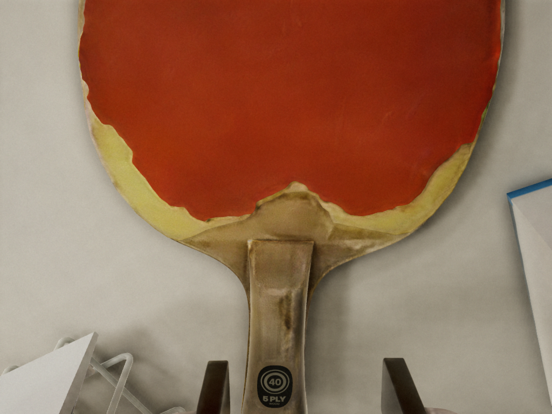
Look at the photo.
1. How far back from the lens is the white dish rack @ <22, 394> (cm)?
21.4 cm.
2. How far back from the lens is pixel <458, 359> (cm)?
27.7 cm.
3. How far back from the lens is pixel <387, 145> (cm)?
20.7 cm.
4. How far back from the lens is pixel <466, 14> (cm)?
18.6 cm.
